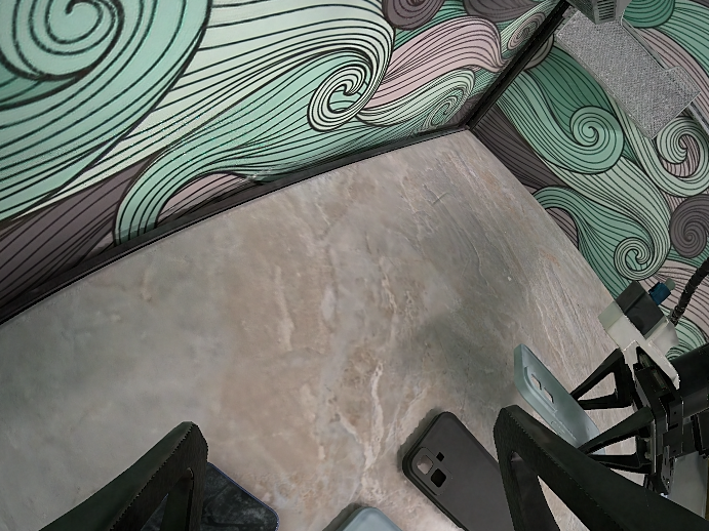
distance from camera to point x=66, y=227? Somewhere near 21 centimeters.
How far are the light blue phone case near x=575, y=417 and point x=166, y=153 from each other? Close to 42 centimeters.
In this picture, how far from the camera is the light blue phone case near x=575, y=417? Estimated at 25 centimeters.
